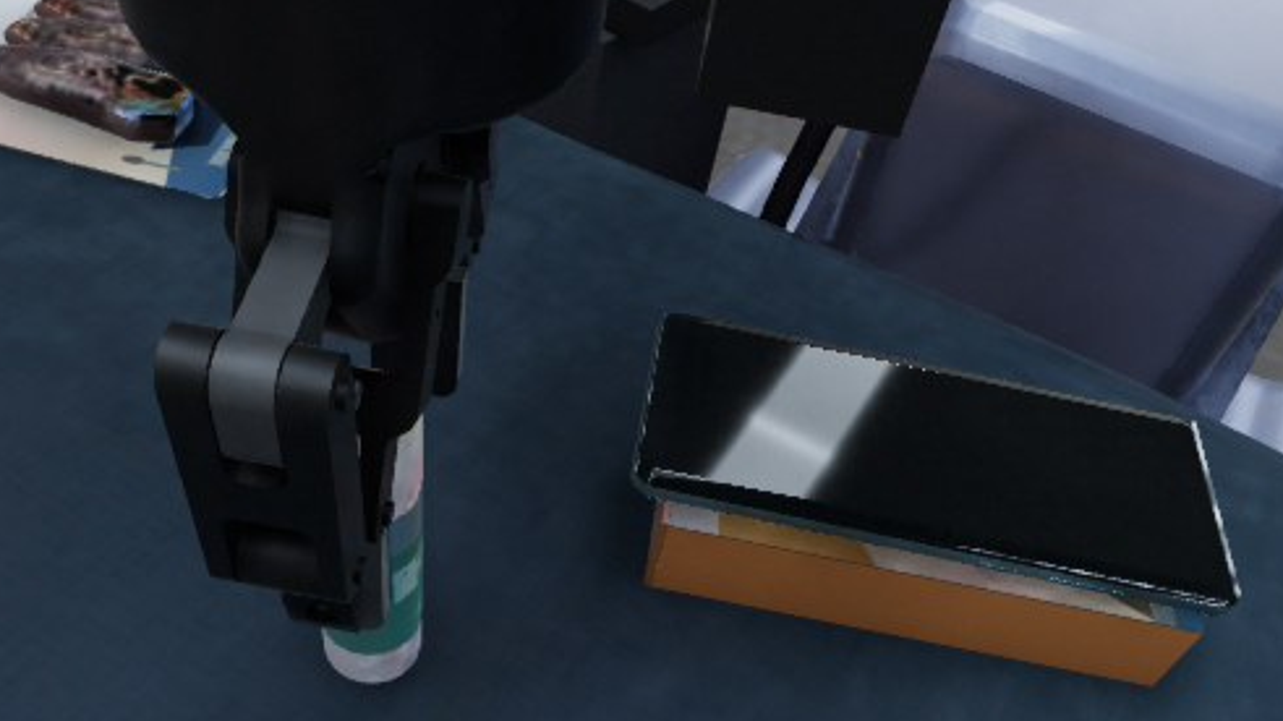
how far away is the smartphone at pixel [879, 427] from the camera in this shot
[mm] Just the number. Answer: 337
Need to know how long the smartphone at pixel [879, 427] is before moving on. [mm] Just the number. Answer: 166
